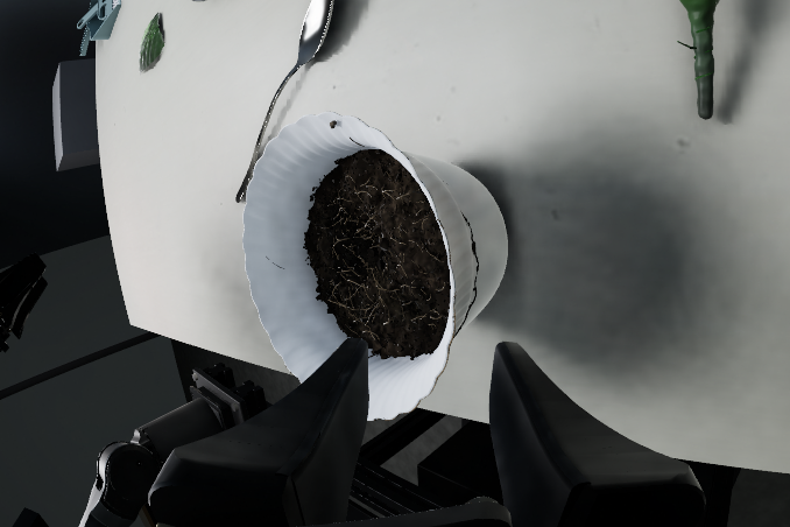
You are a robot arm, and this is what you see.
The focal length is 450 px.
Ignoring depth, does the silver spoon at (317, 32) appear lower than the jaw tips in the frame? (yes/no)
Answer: no
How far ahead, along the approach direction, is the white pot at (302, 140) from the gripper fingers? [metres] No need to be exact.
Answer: 0.07 metres
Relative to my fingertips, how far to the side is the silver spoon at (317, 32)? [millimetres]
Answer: left 75 millimetres
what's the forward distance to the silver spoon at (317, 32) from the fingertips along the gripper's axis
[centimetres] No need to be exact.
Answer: 19 centimetres
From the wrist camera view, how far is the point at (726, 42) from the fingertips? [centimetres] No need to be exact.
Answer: 17 centimetres
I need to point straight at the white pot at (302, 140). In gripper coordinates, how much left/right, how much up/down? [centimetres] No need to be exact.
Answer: left 5 centimetres / up 6 centimetres
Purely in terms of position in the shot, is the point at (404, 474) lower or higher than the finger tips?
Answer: lower
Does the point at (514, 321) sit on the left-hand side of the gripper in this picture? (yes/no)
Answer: no
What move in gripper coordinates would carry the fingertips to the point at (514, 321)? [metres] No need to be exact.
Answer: right 0.04 metres / down 0.04 metres / forward 0.09 metres
